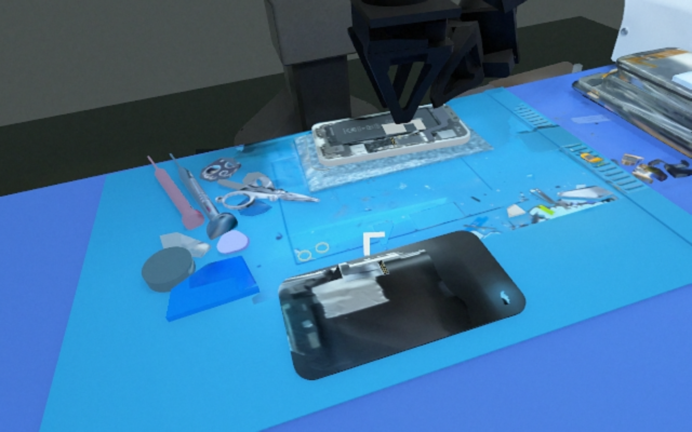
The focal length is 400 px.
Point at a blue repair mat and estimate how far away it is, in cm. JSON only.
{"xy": [638, 258], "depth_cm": 26.2}
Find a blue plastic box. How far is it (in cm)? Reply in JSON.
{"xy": [186, 297], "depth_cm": 26.1}
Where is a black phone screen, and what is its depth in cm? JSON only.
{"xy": [381, 316], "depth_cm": 24.1}
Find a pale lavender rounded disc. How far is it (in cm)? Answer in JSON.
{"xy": [237, 242], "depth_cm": 29.5}
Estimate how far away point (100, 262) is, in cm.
29.8
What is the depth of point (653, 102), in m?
0.353
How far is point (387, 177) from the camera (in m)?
0.348
